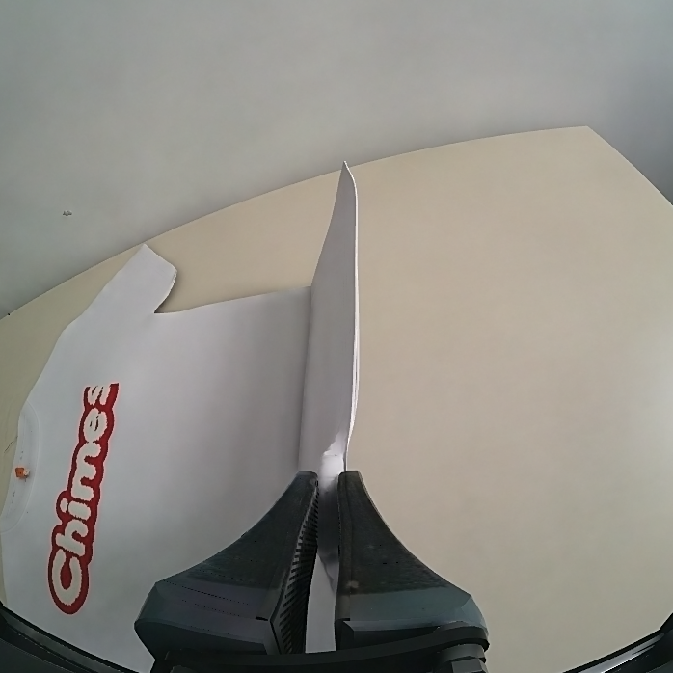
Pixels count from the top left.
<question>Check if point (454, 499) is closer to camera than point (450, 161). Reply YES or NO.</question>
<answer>YES</answer>
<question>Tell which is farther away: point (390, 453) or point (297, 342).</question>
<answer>point (297, 342)</answer>
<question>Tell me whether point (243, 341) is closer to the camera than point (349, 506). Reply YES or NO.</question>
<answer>NO</answer>
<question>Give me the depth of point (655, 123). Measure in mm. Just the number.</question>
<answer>398</answer>
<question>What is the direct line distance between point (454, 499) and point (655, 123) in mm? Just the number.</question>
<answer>725</answer>
